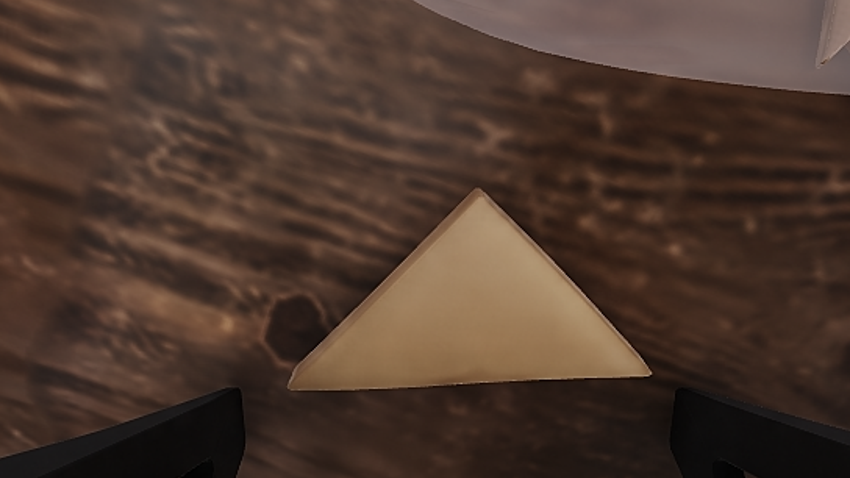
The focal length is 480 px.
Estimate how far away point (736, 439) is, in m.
0.080
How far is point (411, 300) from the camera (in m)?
0.082
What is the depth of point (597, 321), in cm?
8.5
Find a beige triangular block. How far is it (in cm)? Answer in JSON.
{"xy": [472, 294], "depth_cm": 8.3}
